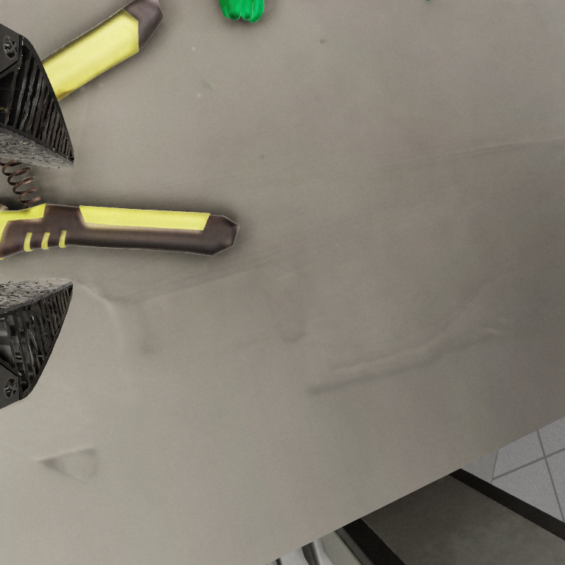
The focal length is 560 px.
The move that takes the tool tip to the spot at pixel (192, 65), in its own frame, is 2.4 cm right, 8.1 cm up and 9.3 cm forward.
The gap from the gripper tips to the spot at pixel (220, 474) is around 14.4 cm.
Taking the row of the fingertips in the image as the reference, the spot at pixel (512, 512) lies below it.
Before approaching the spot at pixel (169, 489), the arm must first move 1.8 cm right and 12.5 cm down.
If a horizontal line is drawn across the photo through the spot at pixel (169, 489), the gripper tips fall above it.
